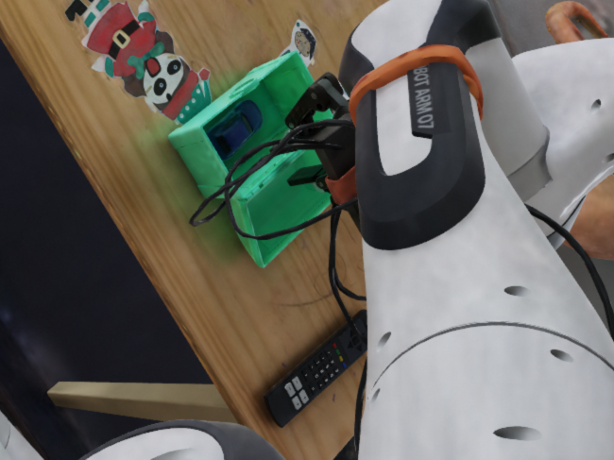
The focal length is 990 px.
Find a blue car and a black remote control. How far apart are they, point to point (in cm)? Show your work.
Blue car: at (230, 138), depth ≈ 91.0 cm
Black remote control: at (324, 360), depth ≈ 96.8 cm
Difference across the image ≈ 23.2 cm
Depth difference = 96.8 - 91.0 = 5.8 cm
Total distance = sqrt(difference across the image^2 + depth difference^2) = sqrt(23.2^2 + 5.8^2) = 23.9 cm
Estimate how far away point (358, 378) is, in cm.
101.6
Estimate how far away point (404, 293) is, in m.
0.41
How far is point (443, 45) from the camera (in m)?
0.52
